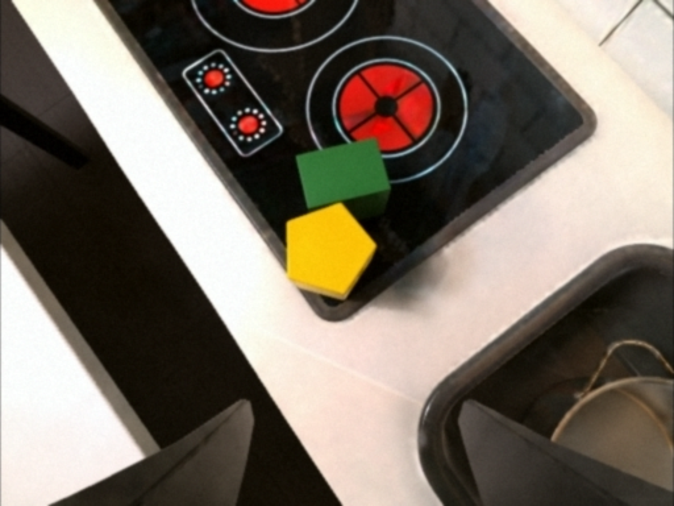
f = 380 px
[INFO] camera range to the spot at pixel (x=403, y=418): 190mm
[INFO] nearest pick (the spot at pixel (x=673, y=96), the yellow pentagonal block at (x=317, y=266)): the yellow pentagonal block at (x=317, y=266)
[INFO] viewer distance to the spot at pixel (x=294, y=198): 208mm
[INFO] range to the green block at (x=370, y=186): 168mm
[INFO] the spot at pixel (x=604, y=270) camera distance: 197mm
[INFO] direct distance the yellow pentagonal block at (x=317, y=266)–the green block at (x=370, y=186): 43mm
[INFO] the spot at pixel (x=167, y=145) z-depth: 220mm
